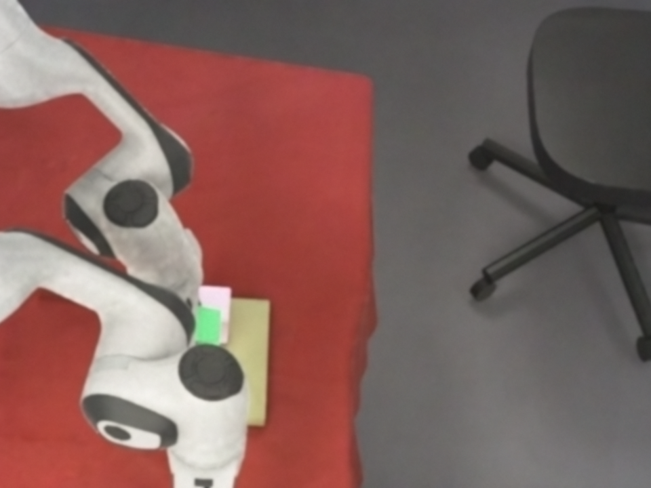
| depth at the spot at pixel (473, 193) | 3.28 meters. |
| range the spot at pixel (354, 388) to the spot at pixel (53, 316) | 0.49 meters. |
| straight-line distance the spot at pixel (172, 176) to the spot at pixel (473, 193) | 1.53 meters. |
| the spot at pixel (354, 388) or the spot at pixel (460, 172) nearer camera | The spot at pixel (354, 388). |
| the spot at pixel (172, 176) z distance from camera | 1.84 meters. |
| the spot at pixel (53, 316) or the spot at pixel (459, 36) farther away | The spot at pixel (459, 36). |
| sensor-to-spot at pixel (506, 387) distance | 2.99 meters. |
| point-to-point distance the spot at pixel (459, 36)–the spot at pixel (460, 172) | 0.43 meters. |
